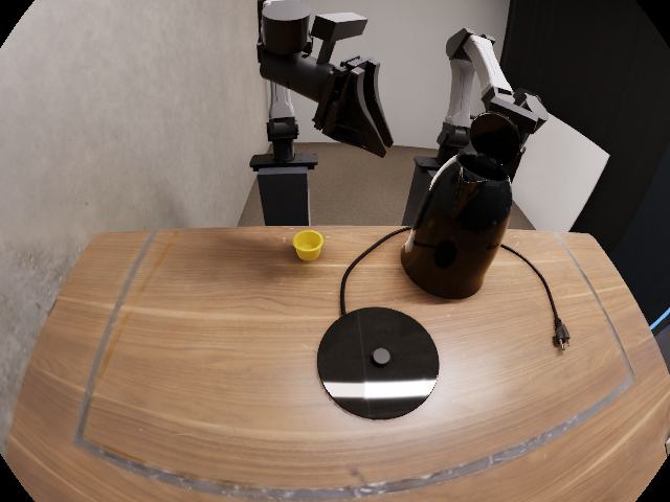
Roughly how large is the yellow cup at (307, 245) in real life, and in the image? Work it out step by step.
Real size ≈ 5.1 cm
Opposite edges: (293, 245), (322, 245)
Size in pixels = 322 - 293 = 29 px
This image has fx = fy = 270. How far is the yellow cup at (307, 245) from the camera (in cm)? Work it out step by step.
Distance = focal length * real size / size in pixels = 270 * 5.1 / 29 = 47.5 cm
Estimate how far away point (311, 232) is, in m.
0.49
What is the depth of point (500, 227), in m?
0.34
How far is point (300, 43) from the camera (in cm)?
25.2
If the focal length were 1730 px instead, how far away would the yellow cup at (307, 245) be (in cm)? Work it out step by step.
Distance = focal length * real size / size in pixels = 1730 * 5.1 / 29 = 304.2 cm
